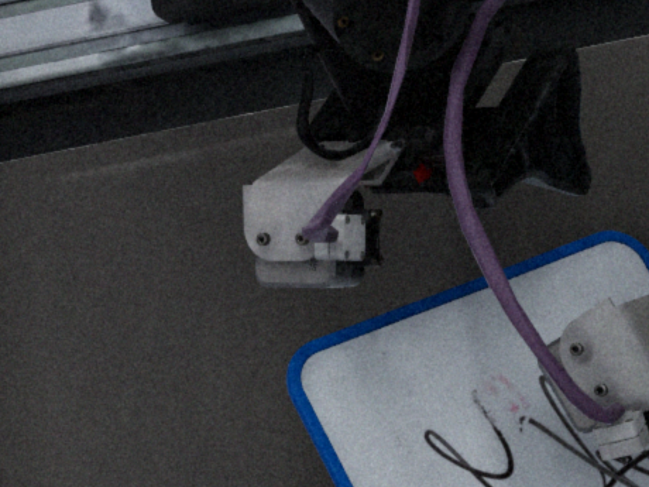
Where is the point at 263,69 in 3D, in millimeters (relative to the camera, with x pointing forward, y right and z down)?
(1157, -34, -95)

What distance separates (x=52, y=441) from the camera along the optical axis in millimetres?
1135

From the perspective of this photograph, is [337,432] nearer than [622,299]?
Yes

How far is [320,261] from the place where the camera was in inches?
34.23

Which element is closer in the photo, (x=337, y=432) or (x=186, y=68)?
(x=337, y=432)

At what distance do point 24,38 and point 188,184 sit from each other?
12.8 centimetres

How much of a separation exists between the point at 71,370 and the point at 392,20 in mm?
399

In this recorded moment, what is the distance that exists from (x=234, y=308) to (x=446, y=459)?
20.5 centimetres

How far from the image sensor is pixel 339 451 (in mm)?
935

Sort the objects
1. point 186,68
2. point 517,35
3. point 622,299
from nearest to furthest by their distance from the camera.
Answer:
point 517,35, point 622,299, point 186,68

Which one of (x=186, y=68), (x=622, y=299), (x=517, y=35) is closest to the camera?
(x=517, y=35)

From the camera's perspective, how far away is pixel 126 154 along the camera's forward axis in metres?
1.15

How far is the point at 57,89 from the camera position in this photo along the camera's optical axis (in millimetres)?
1180

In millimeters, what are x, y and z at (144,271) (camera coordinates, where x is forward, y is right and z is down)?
(1134, -96, 15)

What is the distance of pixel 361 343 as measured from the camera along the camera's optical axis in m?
0.96

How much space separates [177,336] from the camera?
1124 mm

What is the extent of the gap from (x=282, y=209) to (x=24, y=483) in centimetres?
33.0

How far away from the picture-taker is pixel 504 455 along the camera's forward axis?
0.96 meters

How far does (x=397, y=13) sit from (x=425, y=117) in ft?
0.32

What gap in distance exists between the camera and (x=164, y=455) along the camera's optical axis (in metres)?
1.12

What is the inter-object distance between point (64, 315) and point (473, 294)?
258mm

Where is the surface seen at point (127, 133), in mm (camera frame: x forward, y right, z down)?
(1174, -109, -61)
